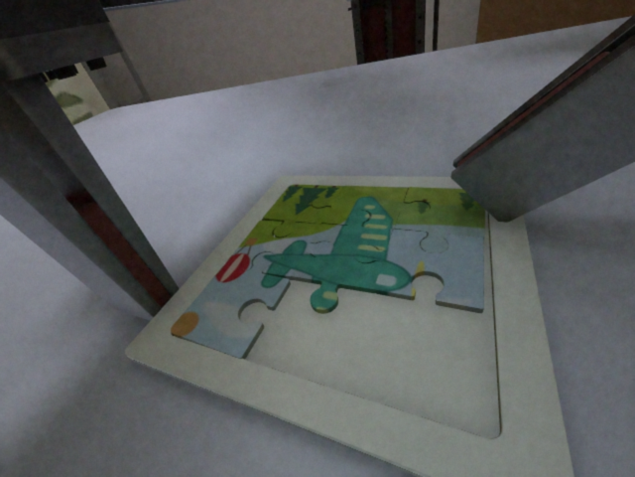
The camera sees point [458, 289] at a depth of 3 inches.
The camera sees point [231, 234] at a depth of 5 inches.
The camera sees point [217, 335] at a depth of 3 inches.
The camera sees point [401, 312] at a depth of 3 inches.
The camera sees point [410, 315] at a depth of 3 inches.
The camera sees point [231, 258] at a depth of 4 inches.
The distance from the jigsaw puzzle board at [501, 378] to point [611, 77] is 3 inches.
